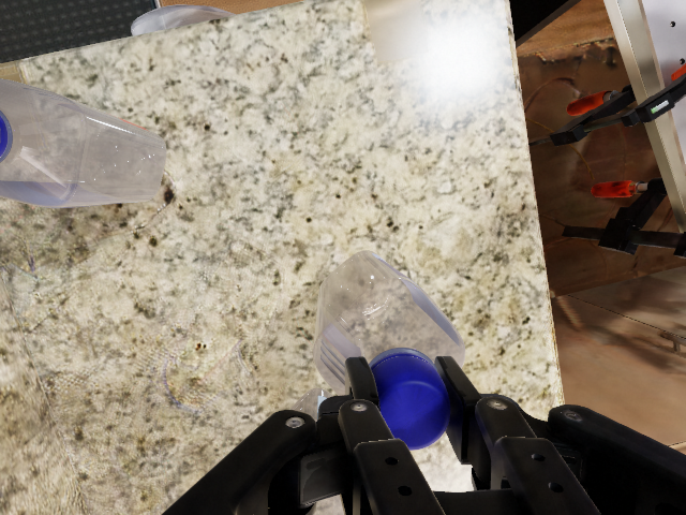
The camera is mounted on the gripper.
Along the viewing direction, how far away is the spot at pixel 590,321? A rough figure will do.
approximately 38 inches
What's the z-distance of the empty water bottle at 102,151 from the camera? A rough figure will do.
approximately 9 inches
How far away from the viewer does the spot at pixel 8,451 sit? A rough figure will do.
approximately 13 inches
